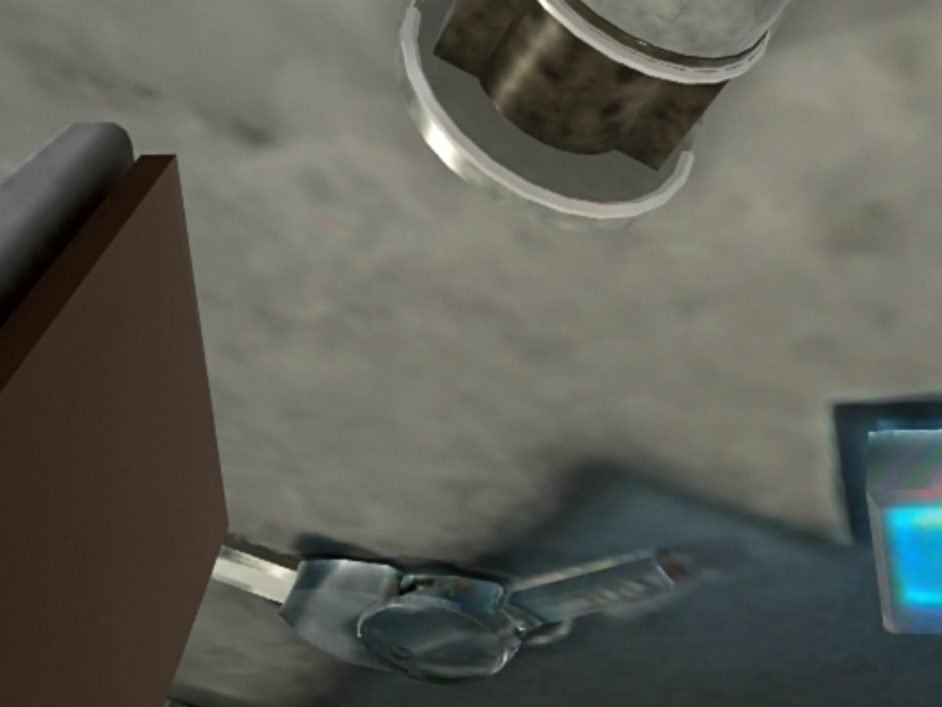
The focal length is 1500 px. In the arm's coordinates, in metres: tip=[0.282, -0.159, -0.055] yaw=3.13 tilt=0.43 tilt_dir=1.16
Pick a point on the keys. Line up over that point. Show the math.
Keys: pixel (408, 617)
Where the gripper would land: (656, 12)
Error right in the picture ≈ -0.035 m
Error up in the picture ≈ -0.123 m
Picture right, in the arm's axes = (cos(yaw), sin(yaw)) = (cos(3.13), sin(3.13)) = (-1.000, 0.012)
Picture up, in the arm's axes = (-sin(yaw), cos(yaw)) = (-0.012, -1.000)
Move = error right · picture right + error up · picture up = -0.035 · (-1.000, 0.012) + (-0.123) · (-0.012, -1.000) = (0.036, 0.123) m
New position = tip + move = (0.282, -0.159) + (0.036, 0.123) = (0.318, -0.036) m
Distance to move = √(0.036² + 0.123²) = 0.128 m
Lined up already (within 0.02 m)? 0.128 ≥ 0.02, so no
